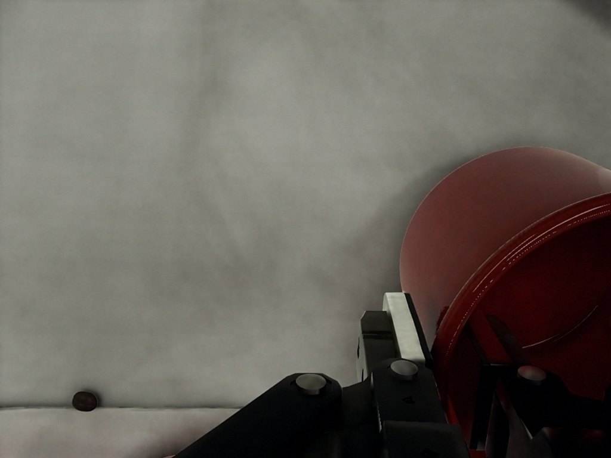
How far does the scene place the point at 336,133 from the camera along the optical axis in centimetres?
22.3

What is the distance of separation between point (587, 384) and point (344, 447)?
122 millimetres

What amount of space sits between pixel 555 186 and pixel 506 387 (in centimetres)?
5.9

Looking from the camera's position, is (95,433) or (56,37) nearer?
(56,37)

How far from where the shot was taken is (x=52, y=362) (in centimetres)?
25.3

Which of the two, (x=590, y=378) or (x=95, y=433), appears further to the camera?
(x=95, y=433)

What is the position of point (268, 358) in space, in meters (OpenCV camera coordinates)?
(-0.015, 0.051, 0.252)

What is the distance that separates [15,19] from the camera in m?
0.211

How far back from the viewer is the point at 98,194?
0.230m

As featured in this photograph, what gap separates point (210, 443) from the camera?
0.100 m

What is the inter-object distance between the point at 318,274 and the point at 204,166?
0.192 ft

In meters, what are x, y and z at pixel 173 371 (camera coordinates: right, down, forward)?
(-0.053, 0.057, 0.254)

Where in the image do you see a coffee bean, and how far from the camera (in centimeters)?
[87,404], 25.3 centimeters

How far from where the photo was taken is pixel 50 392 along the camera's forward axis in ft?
0.843

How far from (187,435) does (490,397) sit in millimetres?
161

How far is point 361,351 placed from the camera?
0.484ft

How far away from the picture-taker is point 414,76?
0.709 feet

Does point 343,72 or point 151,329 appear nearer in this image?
point 343,72
